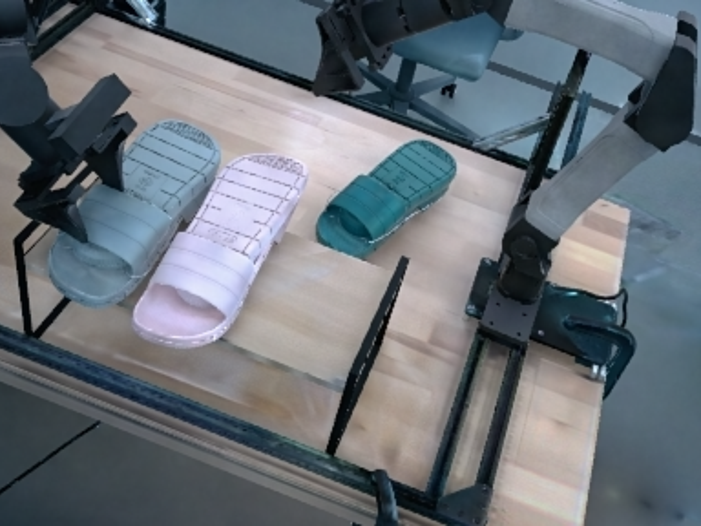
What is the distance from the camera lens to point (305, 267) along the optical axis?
3.489 ft

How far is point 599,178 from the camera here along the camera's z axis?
1063 mm

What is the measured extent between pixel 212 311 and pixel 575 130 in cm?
93.1

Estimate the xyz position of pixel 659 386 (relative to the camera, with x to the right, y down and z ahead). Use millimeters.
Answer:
(860, 343, 2372)

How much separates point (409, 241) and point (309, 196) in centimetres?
17.7

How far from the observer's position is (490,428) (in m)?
1.118

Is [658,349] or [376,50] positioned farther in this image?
[658,349]

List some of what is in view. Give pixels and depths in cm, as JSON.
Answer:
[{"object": "wooden shelf", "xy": [325, 300], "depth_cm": 103.2}, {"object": "green slipper", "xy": [369, 201], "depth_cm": 130.1}, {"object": "grey slipper", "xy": [114, 225], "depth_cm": 97.1}, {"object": "pink slipper", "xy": [183, 263], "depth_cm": 95.3}]

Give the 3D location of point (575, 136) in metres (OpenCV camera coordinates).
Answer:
(0.426, -0.240, 1.619)

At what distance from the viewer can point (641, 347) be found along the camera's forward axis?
2462mm

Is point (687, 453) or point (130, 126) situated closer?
point (130, 126)

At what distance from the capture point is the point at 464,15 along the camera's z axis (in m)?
0.969

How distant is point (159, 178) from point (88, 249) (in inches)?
5.01

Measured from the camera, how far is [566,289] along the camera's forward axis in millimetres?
1284

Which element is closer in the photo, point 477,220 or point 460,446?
point 460,446

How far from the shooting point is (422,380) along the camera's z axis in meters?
1.161

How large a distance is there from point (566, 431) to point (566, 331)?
0.523 ft

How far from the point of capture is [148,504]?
1.881 m
